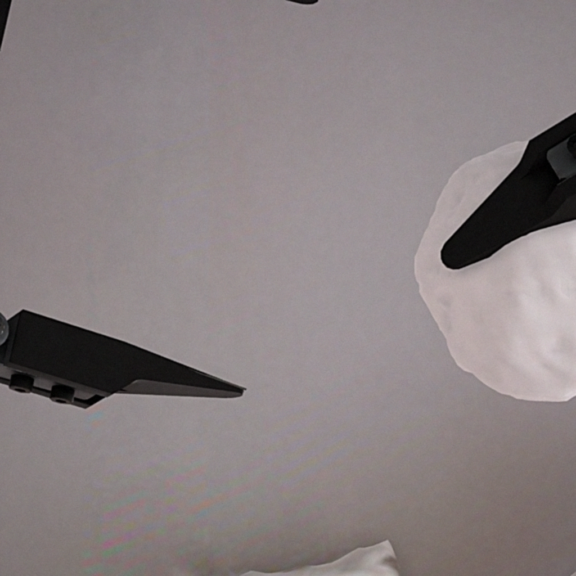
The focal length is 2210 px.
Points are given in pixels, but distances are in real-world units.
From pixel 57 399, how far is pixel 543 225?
0.127m

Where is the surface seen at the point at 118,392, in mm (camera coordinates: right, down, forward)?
(-40, 25, 526)

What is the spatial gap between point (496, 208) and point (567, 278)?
0.025 m

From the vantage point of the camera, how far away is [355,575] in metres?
0.675

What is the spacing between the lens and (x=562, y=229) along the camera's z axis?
543 millimetres

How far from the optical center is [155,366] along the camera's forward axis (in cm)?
51.3

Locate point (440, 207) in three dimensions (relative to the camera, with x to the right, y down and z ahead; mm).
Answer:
(39, -21, 572)

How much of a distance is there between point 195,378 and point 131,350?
0.060 ft

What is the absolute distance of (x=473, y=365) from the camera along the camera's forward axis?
0.567 metres

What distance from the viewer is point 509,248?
0.546 metres

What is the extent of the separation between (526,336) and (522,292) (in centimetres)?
1.2

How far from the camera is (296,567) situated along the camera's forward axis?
68.4 cm

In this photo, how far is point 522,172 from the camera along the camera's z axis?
0.548 metres

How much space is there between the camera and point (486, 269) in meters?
0.549

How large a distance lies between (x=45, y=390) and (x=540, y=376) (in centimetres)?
12.7

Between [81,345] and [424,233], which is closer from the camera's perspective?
[81,345]

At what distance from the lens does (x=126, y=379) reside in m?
0.508

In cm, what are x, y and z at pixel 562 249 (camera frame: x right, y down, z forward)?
(6.7, -0.9, 54.3)

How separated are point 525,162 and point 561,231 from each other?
0.064 feet
